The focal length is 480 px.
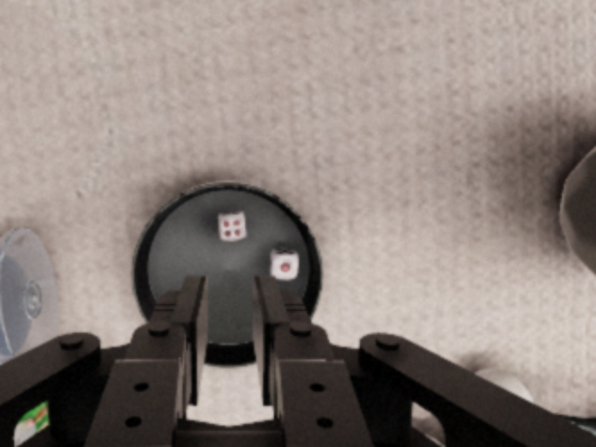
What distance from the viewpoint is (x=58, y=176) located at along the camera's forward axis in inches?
7.98

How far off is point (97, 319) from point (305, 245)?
0.10 metres

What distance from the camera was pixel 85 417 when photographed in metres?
0.10

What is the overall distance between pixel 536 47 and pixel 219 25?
139mm

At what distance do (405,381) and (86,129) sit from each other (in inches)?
6.62

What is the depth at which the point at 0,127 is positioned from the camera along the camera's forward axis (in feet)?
0.64

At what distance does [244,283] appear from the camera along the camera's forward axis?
21.8 centimetres

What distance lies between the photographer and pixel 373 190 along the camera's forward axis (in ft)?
0.74

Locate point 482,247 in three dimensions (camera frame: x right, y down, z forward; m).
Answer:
(0.082, 0.009, 0.238)

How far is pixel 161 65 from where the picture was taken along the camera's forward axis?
19.8 centimetres

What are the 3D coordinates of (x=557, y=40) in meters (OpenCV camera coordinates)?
(0.111, -0.081, 0.219)

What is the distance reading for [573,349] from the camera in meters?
0.26

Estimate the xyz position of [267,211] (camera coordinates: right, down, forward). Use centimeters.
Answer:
(-1.5, -0.6, 21.3)

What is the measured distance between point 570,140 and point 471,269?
7.2 cm

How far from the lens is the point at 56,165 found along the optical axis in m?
0.20

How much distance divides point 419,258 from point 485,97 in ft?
0.26

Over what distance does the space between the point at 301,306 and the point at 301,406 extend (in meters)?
0.06

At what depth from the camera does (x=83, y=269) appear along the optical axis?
0.704 ft
